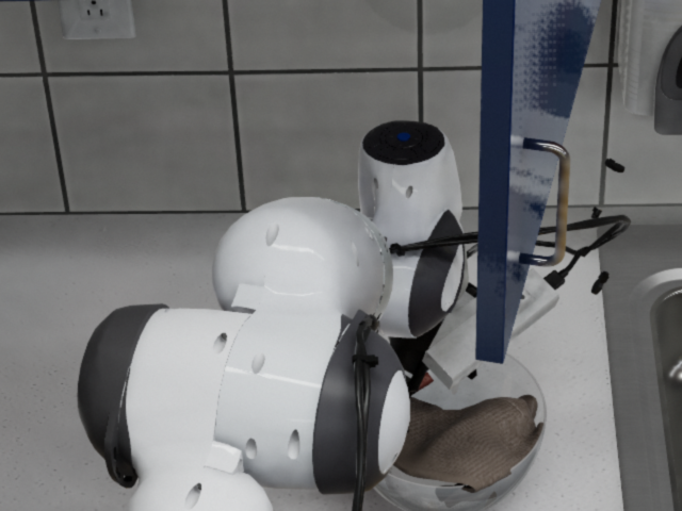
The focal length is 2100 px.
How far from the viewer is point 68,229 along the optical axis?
2374mm

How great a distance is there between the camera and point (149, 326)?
1351 mm

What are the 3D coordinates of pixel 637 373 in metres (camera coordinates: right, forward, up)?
(0.307, 2.176, -0.122)

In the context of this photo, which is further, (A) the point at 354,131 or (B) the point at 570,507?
(A) the point at 354,131

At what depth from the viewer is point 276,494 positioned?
81.84 inches

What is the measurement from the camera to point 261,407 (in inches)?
51.54

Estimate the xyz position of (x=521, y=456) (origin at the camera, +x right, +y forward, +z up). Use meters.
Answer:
(0.171, 1.995, -0.191)

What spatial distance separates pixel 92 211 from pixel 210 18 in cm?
31.2

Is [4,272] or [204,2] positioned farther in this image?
[4,272]

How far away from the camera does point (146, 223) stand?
237.7 cm

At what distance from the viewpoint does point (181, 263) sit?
7.633 feet

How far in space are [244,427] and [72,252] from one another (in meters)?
1.066

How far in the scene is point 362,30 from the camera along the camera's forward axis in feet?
7.222

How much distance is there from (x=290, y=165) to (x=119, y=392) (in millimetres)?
1022

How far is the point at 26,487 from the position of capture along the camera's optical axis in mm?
2097

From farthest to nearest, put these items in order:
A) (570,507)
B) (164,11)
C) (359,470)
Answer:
(164,11)
(570,507)
(359,470)

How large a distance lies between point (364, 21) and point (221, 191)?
0.288m
